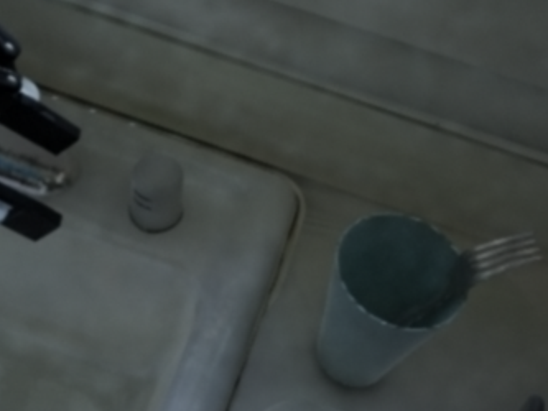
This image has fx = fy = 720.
Input: How far away does the air gap cap at (x=155, y=203) sit from the point where this was shot? Tell me briefly.
Output: Maybe 564 mm.
Input: Find the distance between the green cup at (x=394, y=257) and the air gap cap at (x=155, y=203). Tell me briefly.
Output: They're about 188 mm apart.
Input: Tell me if the green cup at (x=394, y=257) is beyond 1300 mm from the camera. (yes/no)
Output: no
Input: Please report the distance between the lens and point (x=313, y=375). Tell me briefly.
Output: About 555 mm from the camera.
Input: In this picture, how far from the camera is point (x=323, y=55)? Tell me briefly.
Output: I'd say 599 mm.
